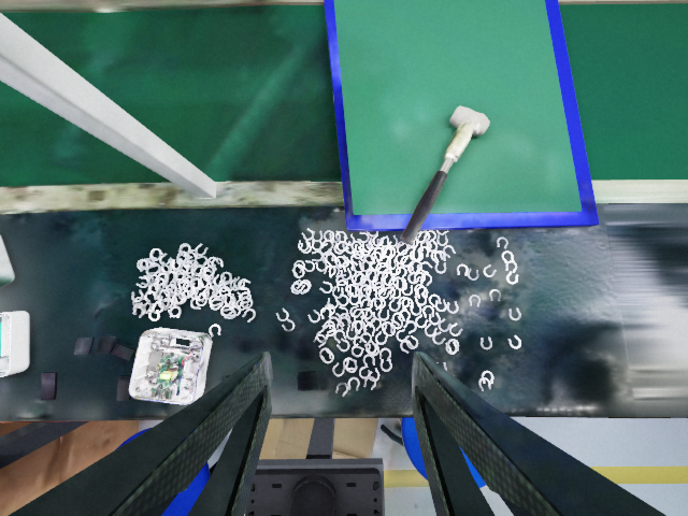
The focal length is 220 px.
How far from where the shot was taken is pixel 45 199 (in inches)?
15.28

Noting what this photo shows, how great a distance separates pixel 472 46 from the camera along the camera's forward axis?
1.333ft

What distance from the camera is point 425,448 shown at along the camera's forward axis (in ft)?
0.236

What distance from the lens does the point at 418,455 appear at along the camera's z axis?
59.2 cm

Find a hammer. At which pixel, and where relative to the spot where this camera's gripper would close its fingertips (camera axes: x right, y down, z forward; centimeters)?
(471, 125), offset (21.0, -26.2, 27.0)

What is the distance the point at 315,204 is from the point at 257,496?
0.455 metres

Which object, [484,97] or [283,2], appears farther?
[283,2]

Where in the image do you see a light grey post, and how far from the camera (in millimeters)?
(79, 103), 188 millimeters

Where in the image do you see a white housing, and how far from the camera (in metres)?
(168,375), 0.330 metres

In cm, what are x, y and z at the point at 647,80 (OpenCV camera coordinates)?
(58.1, -34.1, 42.0)

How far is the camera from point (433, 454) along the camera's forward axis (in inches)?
2.79

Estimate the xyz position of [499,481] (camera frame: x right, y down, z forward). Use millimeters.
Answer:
(29, 41, 41)

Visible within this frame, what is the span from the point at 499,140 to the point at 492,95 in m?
0.087

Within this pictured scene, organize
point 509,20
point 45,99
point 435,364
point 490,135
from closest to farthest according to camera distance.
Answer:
point 435,364, point 45,99, point 490,135, point 509,20

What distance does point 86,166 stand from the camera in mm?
401

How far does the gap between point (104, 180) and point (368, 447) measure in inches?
40.63

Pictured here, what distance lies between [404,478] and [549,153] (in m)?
1.283

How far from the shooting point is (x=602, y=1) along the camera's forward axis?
1.432 ft

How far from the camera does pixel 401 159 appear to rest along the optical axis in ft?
1.246

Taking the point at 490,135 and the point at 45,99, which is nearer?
the point at 45,99
